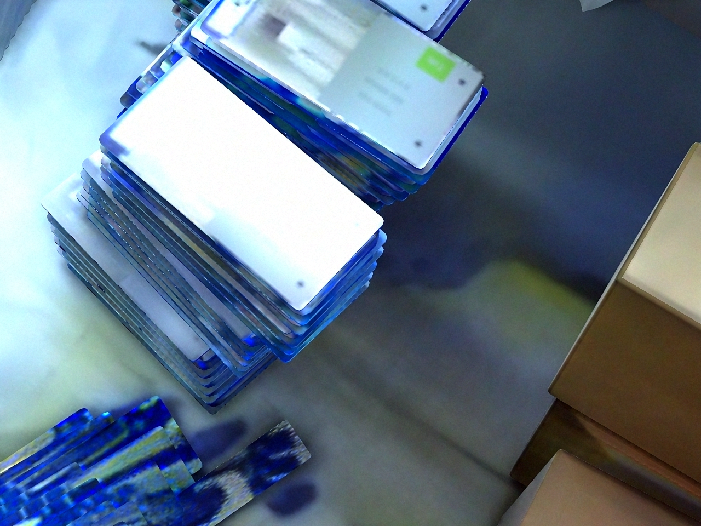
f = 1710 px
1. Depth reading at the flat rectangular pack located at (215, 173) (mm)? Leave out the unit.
890
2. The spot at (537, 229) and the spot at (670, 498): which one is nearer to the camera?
spot at (670, 498)
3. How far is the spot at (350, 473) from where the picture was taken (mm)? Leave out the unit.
1086
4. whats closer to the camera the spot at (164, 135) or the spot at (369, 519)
spot at (164, 135)
